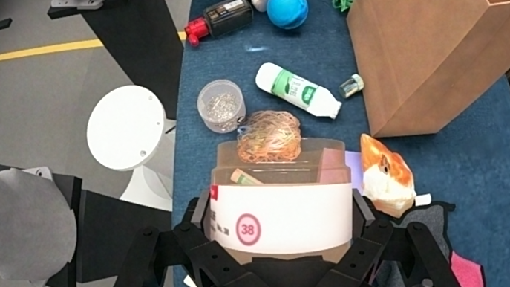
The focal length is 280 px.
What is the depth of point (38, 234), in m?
0.24
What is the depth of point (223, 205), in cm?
13.6
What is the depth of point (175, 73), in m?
0.79
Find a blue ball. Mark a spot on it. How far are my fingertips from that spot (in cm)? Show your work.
Where the fingertips would meet: at (280, 198), depth: about 17.7 cm
Blue ball: at (294, 6), depth: about 39.6 cm
Ahead = object depth - fingertip depth = 39.6 - 17.7 = 21.9 cm
Right of the fingertips: about 3.3 cm
Down from the fingertips: about -20.6 cm
Straight-line distance = sqrt(ahead^2 + right^2 + down^2) = sqrt(21.9^2 + 3.3^2 + (-20.6)^2) = 30.2 cm
